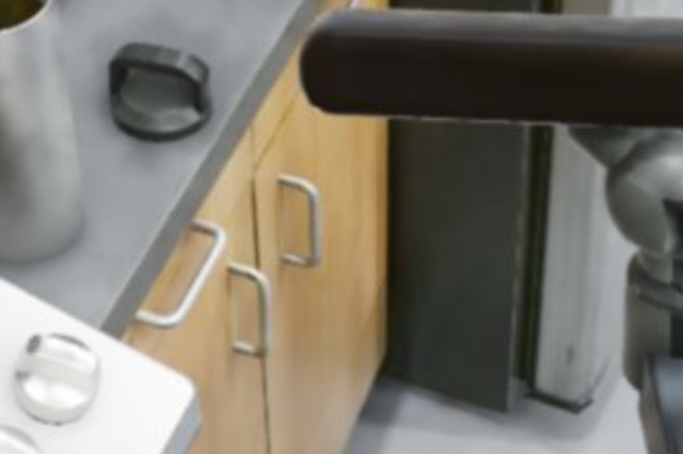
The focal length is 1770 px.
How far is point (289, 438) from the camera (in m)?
1.718
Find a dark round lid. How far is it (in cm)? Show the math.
Pixel: (167, 106)
Edges: (110, 93), (213, 93)
Size in pixels = 213 - 110 = 103 px
True size ≈ 7.5 cm
Depth = focal length · true size / size in pixels = 1770 · 7.5 / 103 = 128.9 cm
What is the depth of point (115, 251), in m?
1.165
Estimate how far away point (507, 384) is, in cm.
200.6
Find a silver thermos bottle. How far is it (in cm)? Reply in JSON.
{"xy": [28, 202], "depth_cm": 112.6}
